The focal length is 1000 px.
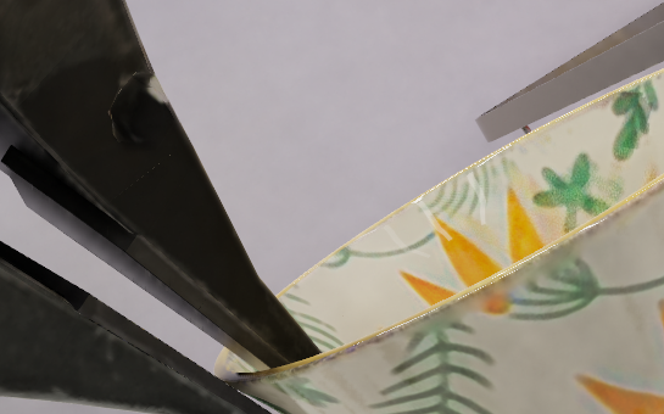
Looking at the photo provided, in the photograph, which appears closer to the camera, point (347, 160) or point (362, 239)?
point (362, 239)

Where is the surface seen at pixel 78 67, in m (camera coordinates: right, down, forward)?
(-0.028, -0.015, 0.109)

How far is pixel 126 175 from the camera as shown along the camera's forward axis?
125 millimetres

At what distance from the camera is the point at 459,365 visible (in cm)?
14.0

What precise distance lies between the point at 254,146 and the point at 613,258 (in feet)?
1.535

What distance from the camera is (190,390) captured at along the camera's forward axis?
149mm

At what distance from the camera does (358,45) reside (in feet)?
1.986

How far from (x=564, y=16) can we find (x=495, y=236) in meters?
0.422

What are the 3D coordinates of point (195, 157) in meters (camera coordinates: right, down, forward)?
(-0.018, -0.007, 0.135)

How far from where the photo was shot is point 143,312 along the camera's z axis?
57.5 cm

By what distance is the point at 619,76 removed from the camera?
1.344 ft

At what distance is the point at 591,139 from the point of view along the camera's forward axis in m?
0.232

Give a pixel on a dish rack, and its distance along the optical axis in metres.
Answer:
(662, 33), 0.380 metres

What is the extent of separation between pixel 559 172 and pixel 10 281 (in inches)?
5.96

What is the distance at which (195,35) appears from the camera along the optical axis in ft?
1.935

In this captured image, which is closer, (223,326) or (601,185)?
(223,326)

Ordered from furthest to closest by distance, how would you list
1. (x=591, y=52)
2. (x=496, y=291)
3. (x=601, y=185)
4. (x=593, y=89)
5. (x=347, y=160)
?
(x=347, y=160) → (x=591, y=52) → (x=593, y=89) → (x=601, y=185) → (x=496, y=291)

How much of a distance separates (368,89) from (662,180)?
1.573 ft
